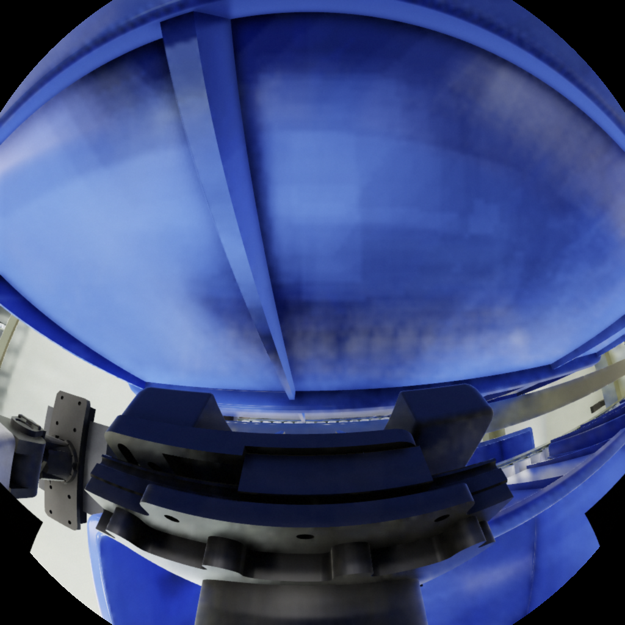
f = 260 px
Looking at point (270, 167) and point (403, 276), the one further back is point (403, 276).
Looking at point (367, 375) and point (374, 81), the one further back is point (367, 375).
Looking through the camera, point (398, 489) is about three centimetres away.
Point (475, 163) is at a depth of three centimetres.
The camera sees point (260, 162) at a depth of three centimetres.
